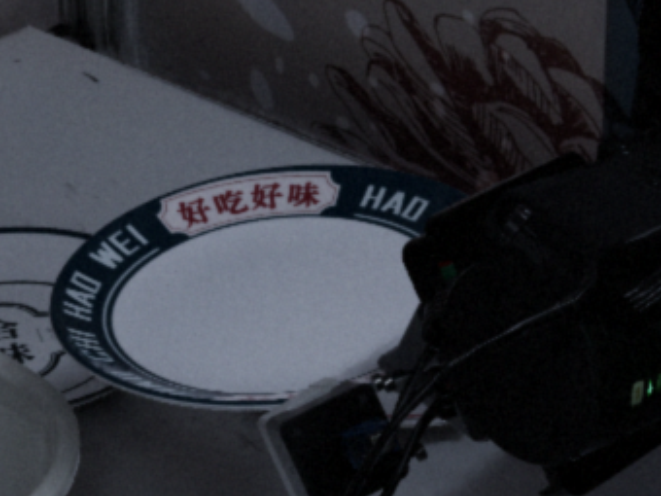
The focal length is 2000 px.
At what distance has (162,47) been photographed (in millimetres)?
1401

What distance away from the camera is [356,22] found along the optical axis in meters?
1.259

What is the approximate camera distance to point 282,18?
4.288ft

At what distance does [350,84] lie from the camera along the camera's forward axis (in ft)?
4.225

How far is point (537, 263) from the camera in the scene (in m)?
0.510

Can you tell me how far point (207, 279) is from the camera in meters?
0.805

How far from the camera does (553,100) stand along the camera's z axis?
1.174 metres

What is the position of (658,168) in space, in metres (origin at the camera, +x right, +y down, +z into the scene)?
(0.090, -0.022, 0.542)

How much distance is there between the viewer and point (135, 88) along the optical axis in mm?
1299

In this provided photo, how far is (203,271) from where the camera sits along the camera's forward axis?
810 millimetres
